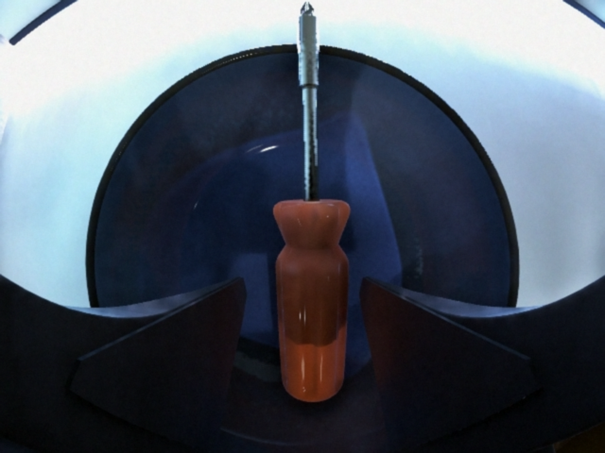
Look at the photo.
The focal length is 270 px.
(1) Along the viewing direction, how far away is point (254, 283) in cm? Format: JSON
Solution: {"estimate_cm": 14.6}
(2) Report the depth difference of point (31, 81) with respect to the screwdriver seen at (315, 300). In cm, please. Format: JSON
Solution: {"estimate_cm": 8.4}
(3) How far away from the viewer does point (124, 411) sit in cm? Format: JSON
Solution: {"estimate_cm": 3.0}
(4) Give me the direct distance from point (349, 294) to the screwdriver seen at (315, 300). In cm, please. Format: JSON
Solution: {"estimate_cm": 5.0}
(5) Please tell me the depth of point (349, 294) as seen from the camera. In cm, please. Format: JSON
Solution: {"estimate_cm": 14.4}
